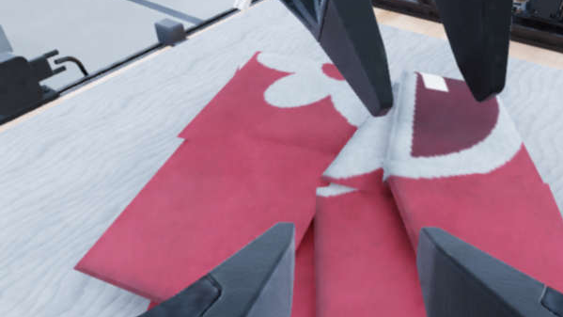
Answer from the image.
Find: distance between gripper tips and the spot at <86, 263>. Report lengths in centimeters. Digits only.
11.2
Find: distance between gripper tips and the spot at <120, 91>. Report lengths in centimeters. Digits only.
27.2
Find: distance between gripper tips and the spot at <7, 156>. Report lengths in centimeters. Digits only.
25.4
